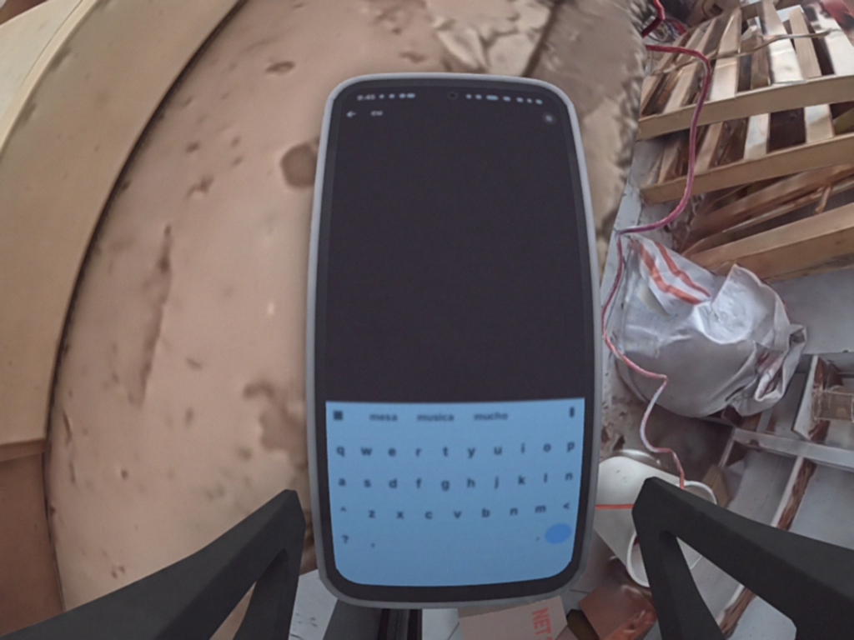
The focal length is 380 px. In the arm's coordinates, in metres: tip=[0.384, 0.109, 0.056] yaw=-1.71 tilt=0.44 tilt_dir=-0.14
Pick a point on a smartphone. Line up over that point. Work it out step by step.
Smartphone: pixel (452, 231)
Going straight down, the gripper lands at: (473, 497)
Offset right in the image ~ -0.006 m
Offset up in the image ~ 0.073 m
Image right, in the arm's axes = (cos(yaw), sin(yaw)) = (cos(-1.71), sin(-1.71)) = (-0.139, -0.990)
Image up, in the arm's axes = (-sin(yaw), cos(yaw)) = (0.990, -0.139)
Move = offset right * image right + offset up * image up = -0.006 * (-0.139, -0.990) + 0.073 * (0.990, -0.139) = (0.073, -0.004) m
Target = tip + move = (0.384, 0.109) + (0.073, -0.004) = (0.457, 0.105) m
Distance to move = sqrt(0.073**2 + (-0.004)**2) = 0.073 m
Lined up before moving (within 0.02 m)? 0.073 >= 0.02, so no
